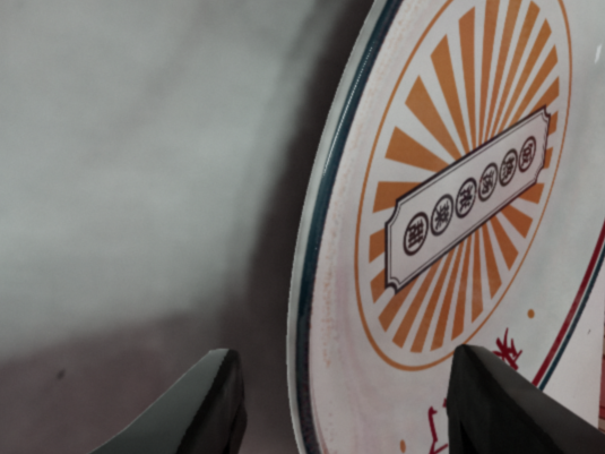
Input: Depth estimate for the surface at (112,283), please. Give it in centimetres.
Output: That's 11.7cm.
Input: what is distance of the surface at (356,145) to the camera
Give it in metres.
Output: About 0.144m from the camera.
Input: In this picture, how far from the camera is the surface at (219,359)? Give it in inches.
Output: It's 4.0in away.
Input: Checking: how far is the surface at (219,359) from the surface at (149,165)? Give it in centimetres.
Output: Roughly 3.7cm in a straight line.
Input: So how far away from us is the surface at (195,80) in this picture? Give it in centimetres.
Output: Estimated at 11.7cm.
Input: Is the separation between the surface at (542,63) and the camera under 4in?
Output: No.
